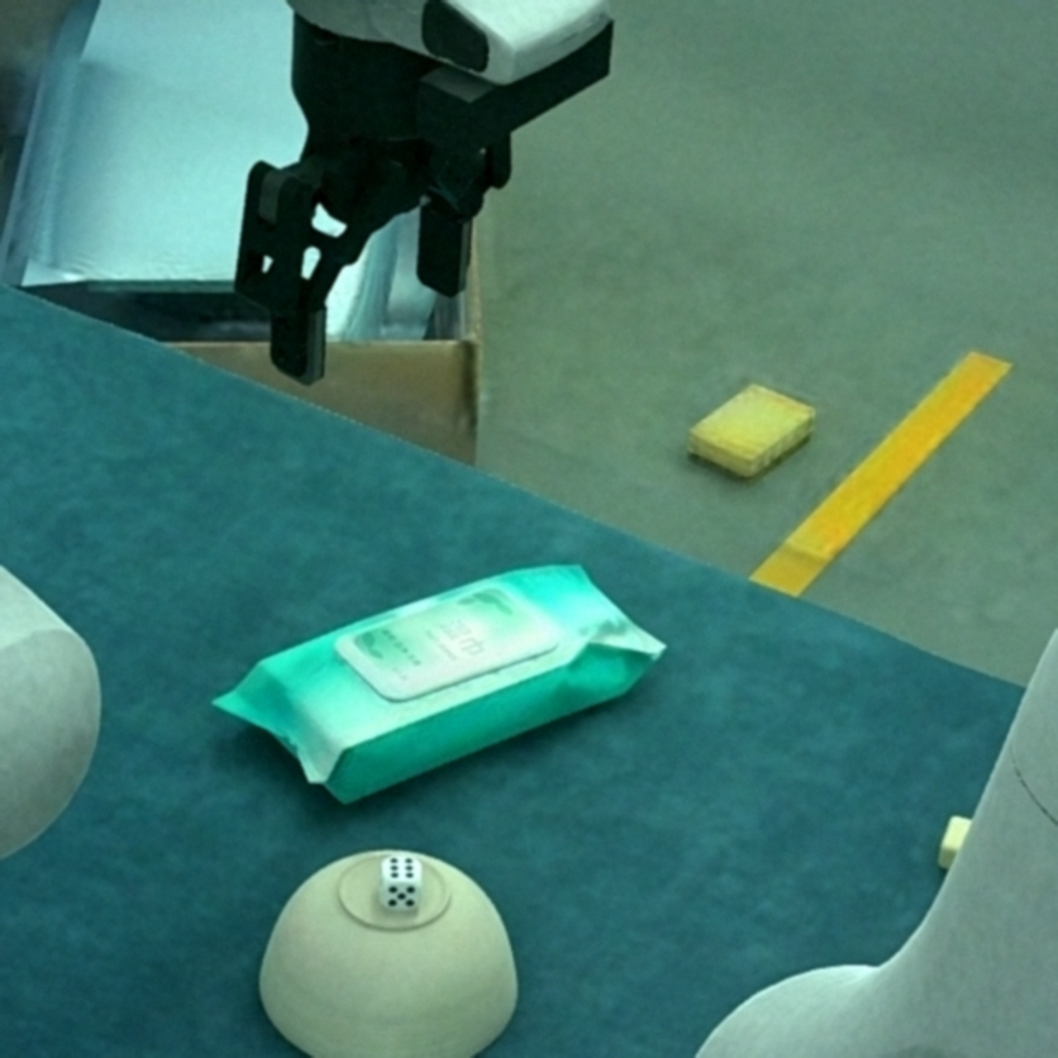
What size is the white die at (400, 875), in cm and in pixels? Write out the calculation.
Actual size ≈ 2.4 cm
Edge pixels: (400, 856), (400, 910)
Size in pixels = 910 − 856 = 54 px
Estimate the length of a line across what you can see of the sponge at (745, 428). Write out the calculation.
Actual size ≈ 7.2 cm
Edge pixels: (726, 403), (775, 467)
Size in pixels = √((775 − 726)² + (467 − 403)²) = 81 px
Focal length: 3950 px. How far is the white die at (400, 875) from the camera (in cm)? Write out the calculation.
Depth = focal length × actual size ÷ size in pixels = 3950 × 2.4 ÷ 54 = 175.6 cm
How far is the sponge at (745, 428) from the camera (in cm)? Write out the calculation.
Depth = focal length × actual size ÷ size in pixels = 3950 × 7.2 ÷ 81 = 351.1 cm
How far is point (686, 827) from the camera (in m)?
1.88
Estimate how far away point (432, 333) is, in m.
3.26
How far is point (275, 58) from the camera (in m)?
3.31
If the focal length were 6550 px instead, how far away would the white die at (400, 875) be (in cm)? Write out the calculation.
Depth = focal length × actual size ÷ size in pixels = 6550 × 2.4 ÷ 54 = 291.1 cm
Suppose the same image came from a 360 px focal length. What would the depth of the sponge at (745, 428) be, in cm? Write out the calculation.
Depth = focal length × actual size ÷ size in pixels = 360 × 7.2 ÷ 81 = 32.0 cm
